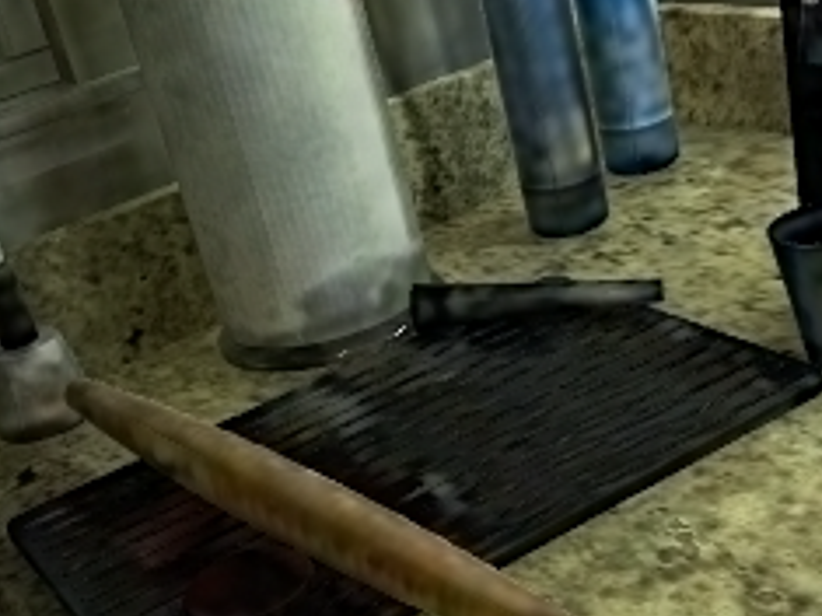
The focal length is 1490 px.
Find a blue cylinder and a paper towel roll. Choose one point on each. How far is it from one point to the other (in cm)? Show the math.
Blue cylinder: pixel (564, 148), depth ≈ 112.1 cm
Paper towel roll: pixel (271, 194), depth ≈ 98.4 cm
Gap in the image plane ≈ 20.8 cm
Depth gap = 112.1 - 98.4 = 13.7 cm
Total distance = √(gap in the image plane² + depth gap²) = √(20.8² + 13.7²) = 24.9 cm
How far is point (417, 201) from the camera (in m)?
1.236
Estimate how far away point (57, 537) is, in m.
0.863
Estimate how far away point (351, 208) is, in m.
1.003
